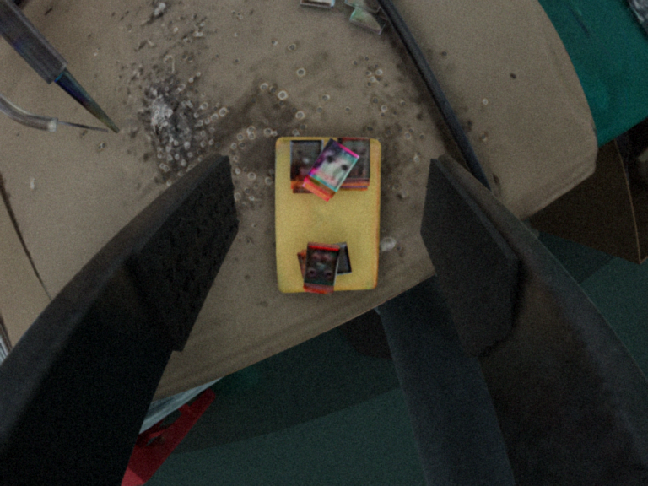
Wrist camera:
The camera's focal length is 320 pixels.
How far is the small flat fragment at pixel 365,19 from me, looking through this camera?
106 mm

Depth of the black power cord at pixel 420,61 from the viewer?
104 mm

The small electronic component at pixel 339,160 or the spot at 68,210: which one is nearer the camera?
The small electronic component at pixel 339,160

What depth would a depth sensor at the camera report for the spot at 201,92?
117 mm

Depth to the small rectangular component at pixel 320,281, please.
119 mm

depth from camera for the spot at 140,80
115 mm

